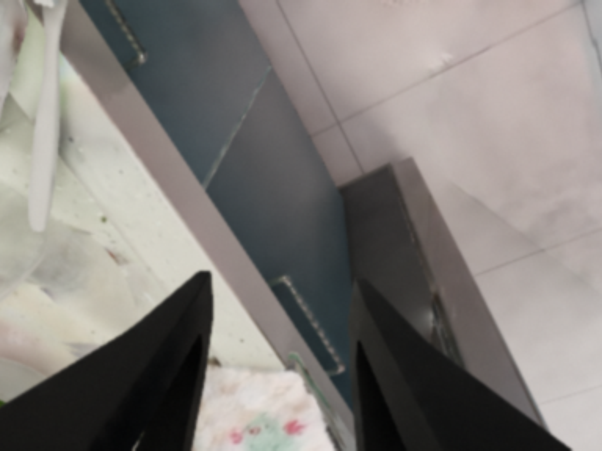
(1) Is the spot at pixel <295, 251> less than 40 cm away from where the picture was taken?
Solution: nope
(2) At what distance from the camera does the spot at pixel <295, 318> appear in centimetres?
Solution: about 54.2 cm
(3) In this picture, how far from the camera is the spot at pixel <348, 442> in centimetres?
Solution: about 42.3 cm
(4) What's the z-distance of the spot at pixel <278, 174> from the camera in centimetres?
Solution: about 73.9 cm
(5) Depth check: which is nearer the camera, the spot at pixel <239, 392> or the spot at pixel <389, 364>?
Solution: the spot at pixel <389, 364>
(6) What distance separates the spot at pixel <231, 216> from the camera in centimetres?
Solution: about 49.1 cm
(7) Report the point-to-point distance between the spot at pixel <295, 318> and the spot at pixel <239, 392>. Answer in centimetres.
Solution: about 18.1 cm
